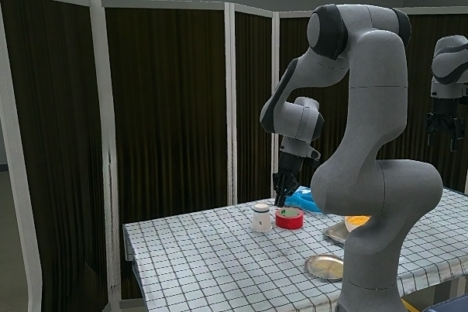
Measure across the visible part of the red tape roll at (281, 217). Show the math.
Physical size ≈ 9.8 cm
Edges: (275, 218), (303, 218)
Apparent size = 303 − 275 = 28 px
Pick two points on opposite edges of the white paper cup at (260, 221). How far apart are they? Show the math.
Physical size ≈ 10.2 cm
Edges: (258, 202), (262, 232)
Apparent size = √((262 − 258)² + (232 − 202)²) = 30 px
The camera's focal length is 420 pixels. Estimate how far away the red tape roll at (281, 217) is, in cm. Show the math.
Distance = focal length × physical size ÷ apparent size = 420 × 9.8 ÷ 28 = 147.0 cm
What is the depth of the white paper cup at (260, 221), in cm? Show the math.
Distance = focal length × physical size ÷ apparent size = 420 × 10.2 ÷ 30 = 142.8 cm
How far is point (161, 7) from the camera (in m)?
1.604
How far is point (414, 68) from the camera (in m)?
1.944
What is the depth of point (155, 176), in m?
1.770
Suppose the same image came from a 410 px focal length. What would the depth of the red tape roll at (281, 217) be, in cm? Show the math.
Distance = focal length × physical size ÷ apparent size = 410 × 9.8 ÷ 28 = 143.5 cm
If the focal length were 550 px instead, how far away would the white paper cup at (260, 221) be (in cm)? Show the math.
Distance = focal length × physical size ÷ apparent size = 550 × 10.2 ÷ 30 = 187.0 cm
